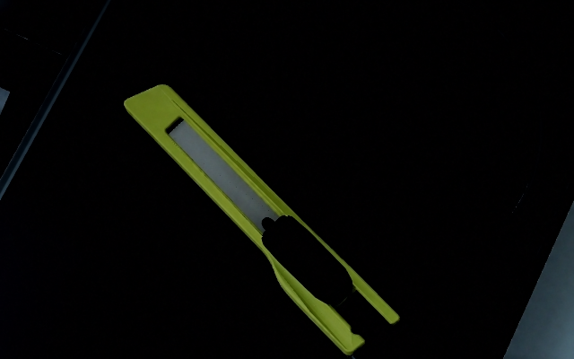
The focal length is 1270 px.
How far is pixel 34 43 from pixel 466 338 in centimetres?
14.9

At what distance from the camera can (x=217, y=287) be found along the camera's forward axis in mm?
336

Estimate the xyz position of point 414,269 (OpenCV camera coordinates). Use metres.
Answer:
(0.034, 0.024, 0.338)

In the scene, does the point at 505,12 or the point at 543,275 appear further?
the point at 543,275

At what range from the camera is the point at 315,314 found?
1.068ft

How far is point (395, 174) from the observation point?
0.345 meters

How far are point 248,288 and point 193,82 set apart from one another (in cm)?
6.0

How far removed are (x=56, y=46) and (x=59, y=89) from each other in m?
0.075

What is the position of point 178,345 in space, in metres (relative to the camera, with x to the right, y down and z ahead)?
(-0.029, 0.044, 0.335)

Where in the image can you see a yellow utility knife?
(341, 319)

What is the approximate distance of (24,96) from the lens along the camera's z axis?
366mm

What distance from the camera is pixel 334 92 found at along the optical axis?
0.351 metres

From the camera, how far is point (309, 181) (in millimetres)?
345

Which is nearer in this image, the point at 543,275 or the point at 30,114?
the point at 30,114

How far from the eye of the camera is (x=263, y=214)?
0.336 m

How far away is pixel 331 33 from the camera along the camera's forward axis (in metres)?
0.355

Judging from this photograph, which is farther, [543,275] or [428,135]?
[543,275]

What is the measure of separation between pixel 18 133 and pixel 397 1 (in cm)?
11.5
